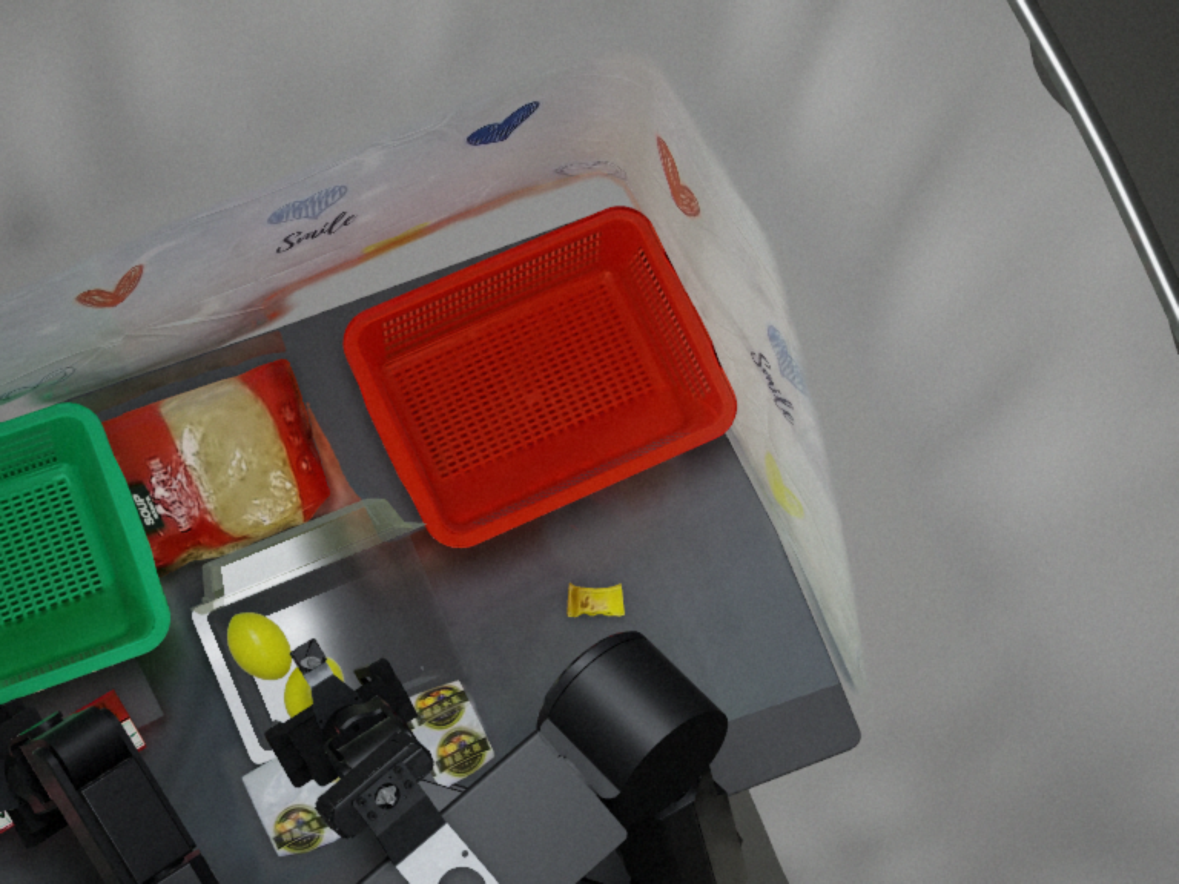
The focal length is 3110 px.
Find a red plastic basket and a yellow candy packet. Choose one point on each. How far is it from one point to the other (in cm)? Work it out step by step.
Red plastic basket: pixel (562, 355), depth ≈ 317.1 cm
Yellow candy packet: pixel (610, 603), depth ≈ 311.7 cm
Offset across the image ≈ 25.6 cm
Depth offset = 317.1 - 311.7 = 5.4 cm
Total distance = √(offset across the image² + depth offset²) = √(25.6² + 5.4²) = 26.2 cm
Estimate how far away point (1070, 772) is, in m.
2.563
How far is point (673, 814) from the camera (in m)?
2.567
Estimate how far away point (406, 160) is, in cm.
285.5
